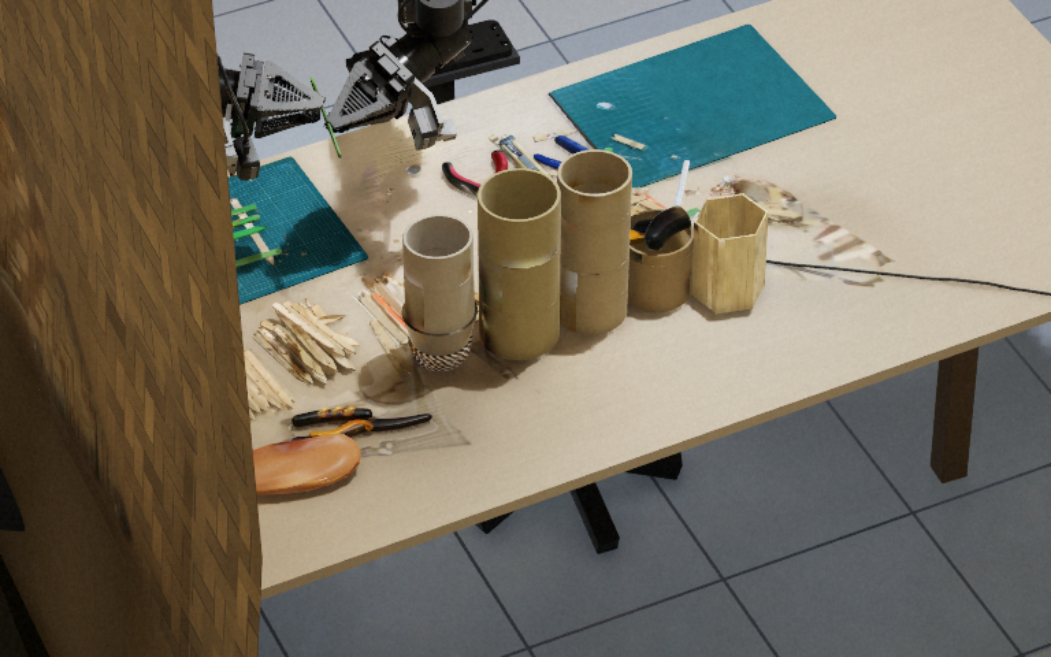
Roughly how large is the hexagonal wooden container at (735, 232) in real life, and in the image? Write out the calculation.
True span ≈ 13.8 cm
Opposite edges: (727, 311), (731, 195)
Apparent span = √((731 − 727)² + (311 − 195)²) = 116 px
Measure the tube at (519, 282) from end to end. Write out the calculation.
True span ≈ 23.2 cm
Opposite edges: (519, 168), (519, 359)
Apparent span = 359 − 168 = 191 px
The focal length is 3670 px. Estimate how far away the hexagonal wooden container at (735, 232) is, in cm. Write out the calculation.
Distance = focal length × true span ÷ apparent span = 3670 × 13.8 ÷ 116 = 436.6 cm
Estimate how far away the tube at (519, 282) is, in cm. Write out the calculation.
Distance = focal length × true span ÷ apparent span = 3670 × 23.2 ÷ 191 = 445.8 cm
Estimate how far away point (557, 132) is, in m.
4.607
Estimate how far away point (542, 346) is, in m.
4.296
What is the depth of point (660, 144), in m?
4.586
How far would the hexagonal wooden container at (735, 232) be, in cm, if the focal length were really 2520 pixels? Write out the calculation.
Distance = focal length × true span ÷ apparent span = 2520 × 13.8 ÷ 116 = 299.8 cm
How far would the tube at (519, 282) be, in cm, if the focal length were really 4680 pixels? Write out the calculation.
Distance = focal length × true span ÷ apparent span = 4680 × 23.2 ÷ 191 = 568.5 cm
